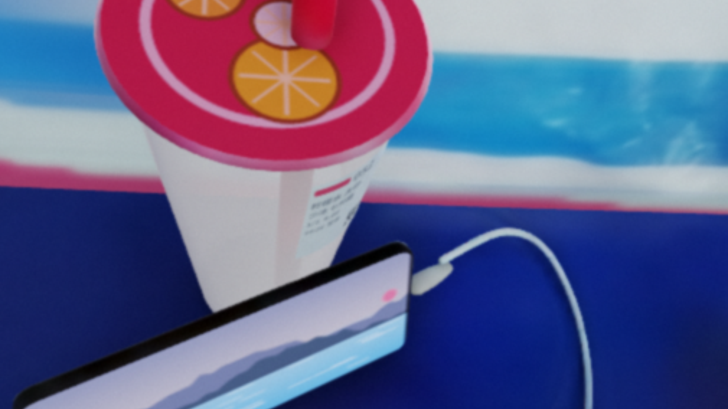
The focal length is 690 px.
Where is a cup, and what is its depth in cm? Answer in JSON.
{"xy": [260, 74], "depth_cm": 18.8}
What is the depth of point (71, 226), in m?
0.338
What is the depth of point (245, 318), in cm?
26.4
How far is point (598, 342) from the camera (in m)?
0.373
